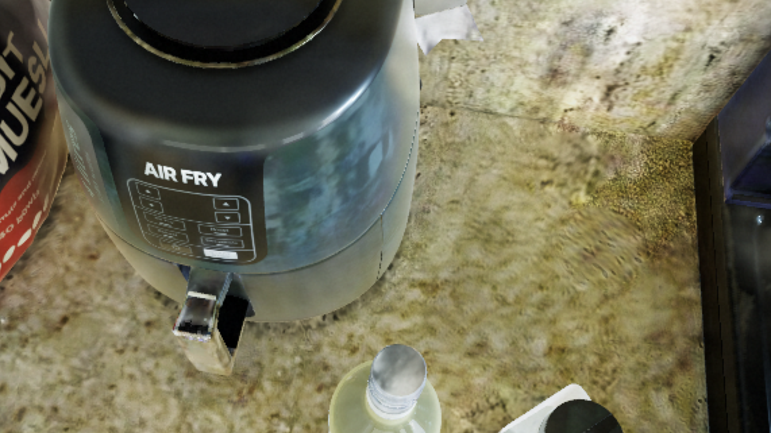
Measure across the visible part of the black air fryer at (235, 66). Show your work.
True size ≈ 24.9 cm
Edges: (48, 56), (419, 77)
Size in the image = √((419 - 48)² + (77 - 56)²) = 372 px
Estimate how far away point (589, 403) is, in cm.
54.8
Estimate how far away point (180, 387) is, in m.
0.711
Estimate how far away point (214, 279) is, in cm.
58.7
